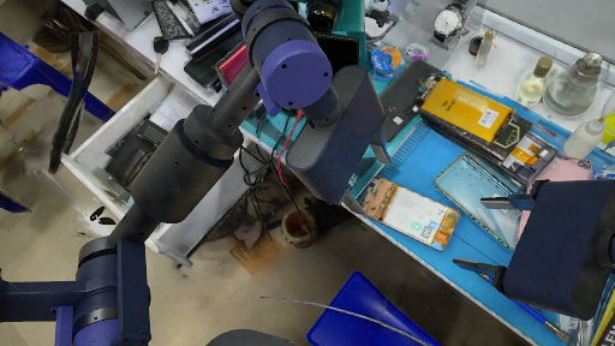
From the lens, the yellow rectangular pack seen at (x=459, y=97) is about 74.3 cm away.
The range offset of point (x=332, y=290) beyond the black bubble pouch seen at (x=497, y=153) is 69.2 cm.
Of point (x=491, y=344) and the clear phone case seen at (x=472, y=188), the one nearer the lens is the clear phone case seen at (x=472, y=188).
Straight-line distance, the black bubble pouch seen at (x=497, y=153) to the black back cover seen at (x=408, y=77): 20.6 cm.
